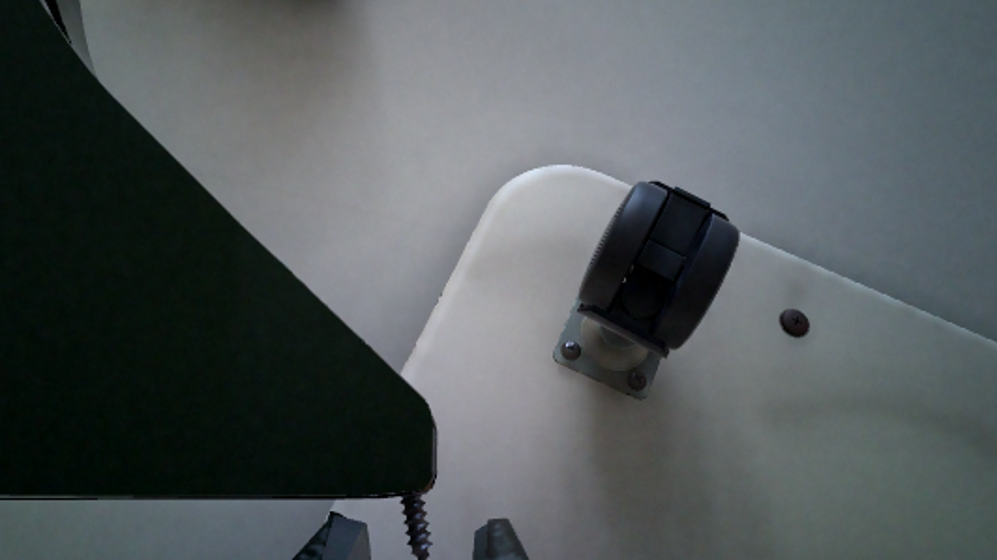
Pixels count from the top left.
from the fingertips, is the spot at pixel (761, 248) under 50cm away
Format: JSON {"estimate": true}
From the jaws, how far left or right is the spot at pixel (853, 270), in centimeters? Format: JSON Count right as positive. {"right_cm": 15.5}
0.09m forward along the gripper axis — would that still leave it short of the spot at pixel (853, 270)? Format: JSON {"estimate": true}
